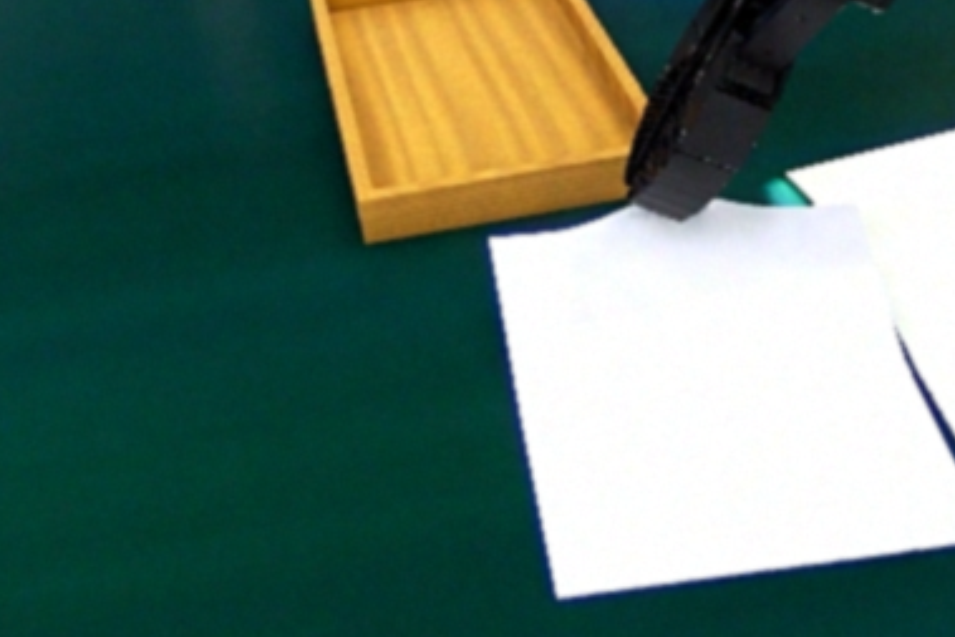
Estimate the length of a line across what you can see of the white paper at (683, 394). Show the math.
True size ~ 16.0 cm
Endpoints: (521, 424), (904, 355)
Size in the image = sqrt((904 - 521)**2 + (424 - 355)**2) = 389 px
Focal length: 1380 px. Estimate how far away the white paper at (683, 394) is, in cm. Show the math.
Distance from the camera = focal length * true size / size in the image = 1380 * 16.0 / 389 = 56.8 cm
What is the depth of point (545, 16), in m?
0.86
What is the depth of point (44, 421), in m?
0.59
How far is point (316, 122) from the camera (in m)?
0.79
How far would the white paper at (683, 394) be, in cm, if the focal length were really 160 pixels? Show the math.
Distance from the camera = focal length * true size / size in the image = 160 * 16.0 / 389 = 6.6 cm
